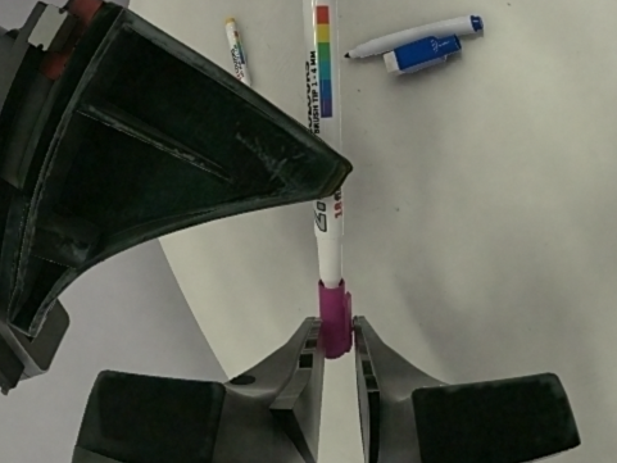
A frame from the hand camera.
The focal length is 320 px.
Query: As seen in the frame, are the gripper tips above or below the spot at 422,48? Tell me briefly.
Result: The gripper tips appear below the spot at 422,48 in the frame.
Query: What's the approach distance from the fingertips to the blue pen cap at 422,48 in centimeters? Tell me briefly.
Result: 8.6 centimeters along the approach axis.
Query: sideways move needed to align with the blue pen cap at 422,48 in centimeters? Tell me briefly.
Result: From here, 4.2 centimeters to the right.
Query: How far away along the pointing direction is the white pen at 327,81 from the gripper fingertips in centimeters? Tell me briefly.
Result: That'd be 1.9 centimeters.
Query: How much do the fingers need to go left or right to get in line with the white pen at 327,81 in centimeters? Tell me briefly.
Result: Close to 0.3 centimeters to the left.
